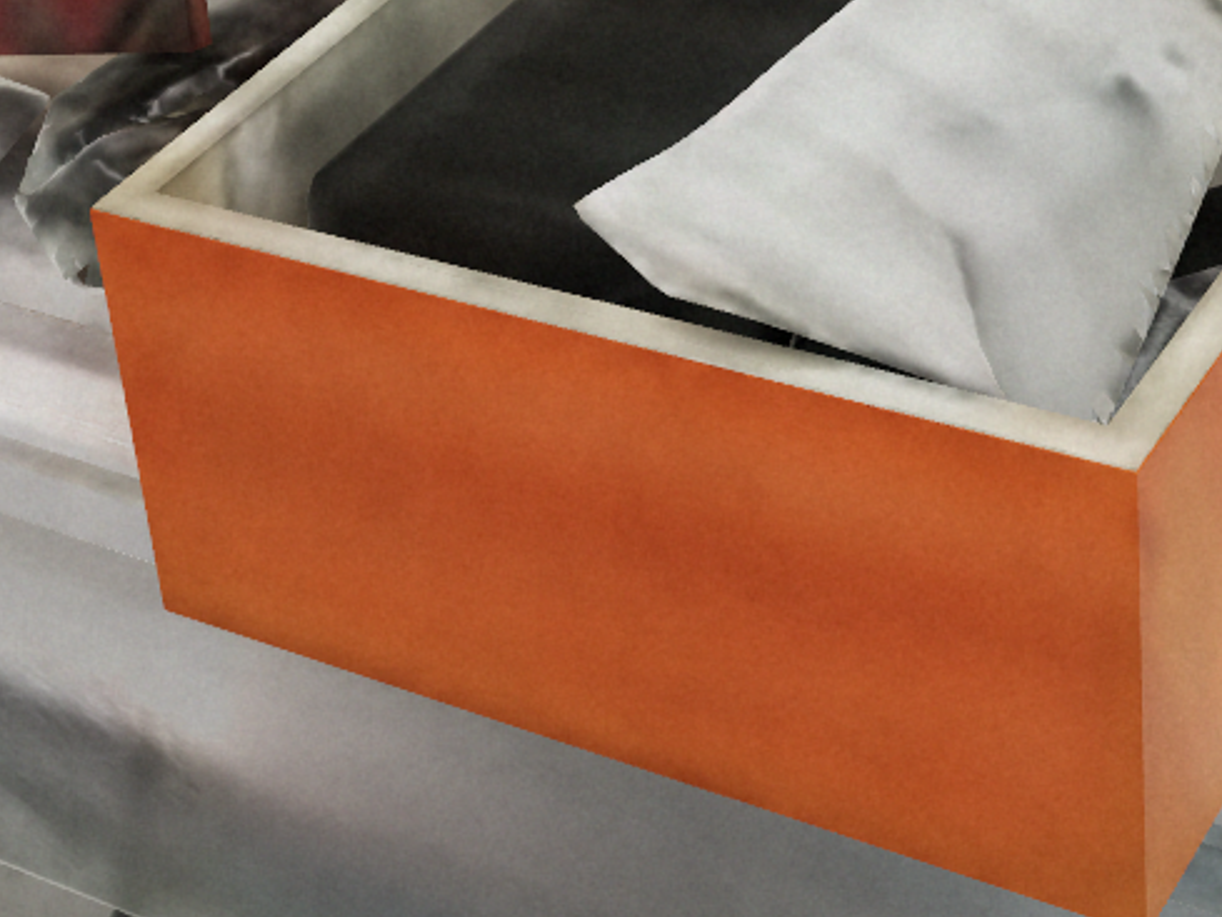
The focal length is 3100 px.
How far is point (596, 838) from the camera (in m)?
0.460
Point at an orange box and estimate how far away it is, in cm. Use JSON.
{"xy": [825, 508], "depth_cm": 32.6}
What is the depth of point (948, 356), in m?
0.329
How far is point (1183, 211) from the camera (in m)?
0.387
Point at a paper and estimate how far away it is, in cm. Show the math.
Pixel: (1100, 91)
Opposite edges: (839, 12), (1129, 372)
Size in the image = √((1129 − 839)² + (372 − 12)²) = 462 px
Physical size ≈ 5.6 cm
Depth = focal length × physical size ÷ size in the image = 3100 × 5.6 ÷ 462 = 37.6 cm
